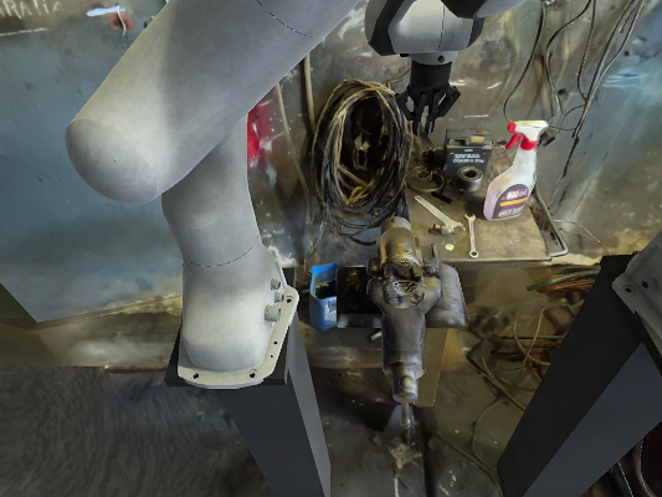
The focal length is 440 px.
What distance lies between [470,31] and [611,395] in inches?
25.19

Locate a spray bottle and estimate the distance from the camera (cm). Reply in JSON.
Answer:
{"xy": [516, 190], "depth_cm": 101.1}

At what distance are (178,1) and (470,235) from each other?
845mm

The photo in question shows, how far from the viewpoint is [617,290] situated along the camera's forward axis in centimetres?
65.8

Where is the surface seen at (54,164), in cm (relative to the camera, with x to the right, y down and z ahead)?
(-78.1, -23.6, 121.4)

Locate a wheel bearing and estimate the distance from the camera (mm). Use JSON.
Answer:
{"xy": [468, 183], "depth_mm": 1137}

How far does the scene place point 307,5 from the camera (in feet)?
1.009

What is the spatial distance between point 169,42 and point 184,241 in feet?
0.829

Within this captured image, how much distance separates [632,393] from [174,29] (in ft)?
2.814

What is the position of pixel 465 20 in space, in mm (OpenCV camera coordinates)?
(197, -336, 655)

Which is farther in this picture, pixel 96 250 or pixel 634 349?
pixel 96 250

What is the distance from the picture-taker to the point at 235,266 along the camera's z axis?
576mm

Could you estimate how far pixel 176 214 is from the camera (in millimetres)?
518

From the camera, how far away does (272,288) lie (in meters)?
0.636

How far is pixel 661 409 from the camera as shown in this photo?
0.794 m

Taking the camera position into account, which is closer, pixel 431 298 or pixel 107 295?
pixel 431 298

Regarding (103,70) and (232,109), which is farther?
(103,70)

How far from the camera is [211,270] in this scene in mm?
572

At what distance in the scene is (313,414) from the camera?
3.396 ft
